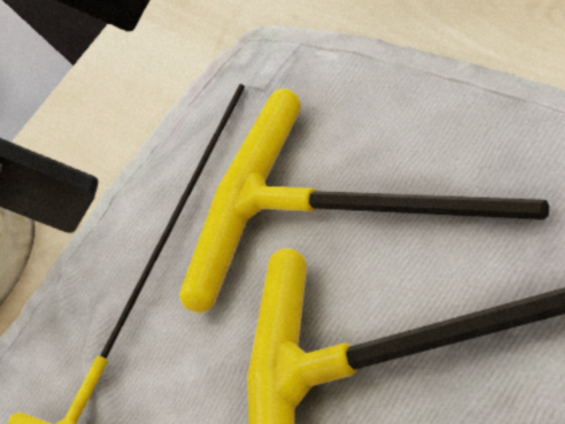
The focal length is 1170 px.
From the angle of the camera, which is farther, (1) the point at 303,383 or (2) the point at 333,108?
(2) the point at 333,108

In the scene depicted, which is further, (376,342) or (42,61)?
(42,61)

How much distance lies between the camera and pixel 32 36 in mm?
1975

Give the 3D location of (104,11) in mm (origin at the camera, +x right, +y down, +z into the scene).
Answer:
(-62, -69, 407)

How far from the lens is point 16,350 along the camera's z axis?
64.2 cm

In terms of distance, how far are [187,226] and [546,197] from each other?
0.679ft

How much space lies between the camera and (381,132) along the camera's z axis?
1.871ft

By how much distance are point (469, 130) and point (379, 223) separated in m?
0.060

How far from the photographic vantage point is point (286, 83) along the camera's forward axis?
637mm

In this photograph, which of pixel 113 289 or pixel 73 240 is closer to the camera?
pixel 113 289

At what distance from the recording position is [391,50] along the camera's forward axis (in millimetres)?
604

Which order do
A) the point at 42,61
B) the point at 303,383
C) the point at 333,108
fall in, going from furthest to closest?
the point at 42,61 → the point at 333,108 → the point at 303,383

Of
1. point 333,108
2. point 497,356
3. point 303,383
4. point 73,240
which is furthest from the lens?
point 73,240

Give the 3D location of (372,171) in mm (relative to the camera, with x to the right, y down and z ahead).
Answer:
(43, -20, 562)

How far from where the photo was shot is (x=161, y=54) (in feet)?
2.396

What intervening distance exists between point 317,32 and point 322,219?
0.439 feet

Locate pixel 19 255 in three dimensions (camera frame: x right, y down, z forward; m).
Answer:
(-0.152, 0.025, 0.682)

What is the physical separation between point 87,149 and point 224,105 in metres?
0.108

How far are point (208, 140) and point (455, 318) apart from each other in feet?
0.744

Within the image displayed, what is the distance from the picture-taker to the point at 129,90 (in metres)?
0.728

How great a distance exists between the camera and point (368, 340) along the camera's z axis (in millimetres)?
502

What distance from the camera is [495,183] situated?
1.683ft

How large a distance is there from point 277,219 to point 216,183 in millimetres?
54
